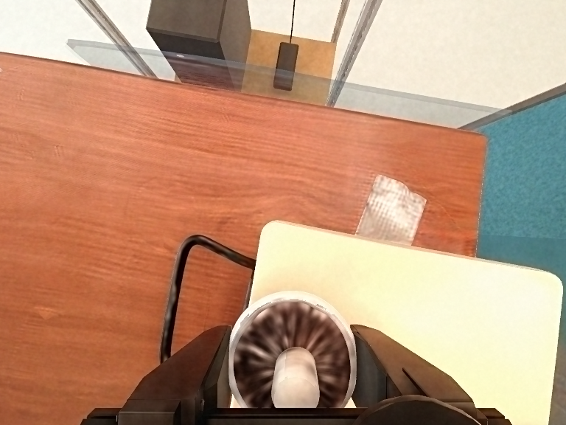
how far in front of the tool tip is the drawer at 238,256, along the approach 3.2 inches
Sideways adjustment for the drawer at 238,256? left: 1.3 inches
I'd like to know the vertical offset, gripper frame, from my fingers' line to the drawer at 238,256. up: 1.2 inches
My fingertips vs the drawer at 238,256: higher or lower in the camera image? lower
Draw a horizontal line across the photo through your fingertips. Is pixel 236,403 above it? no
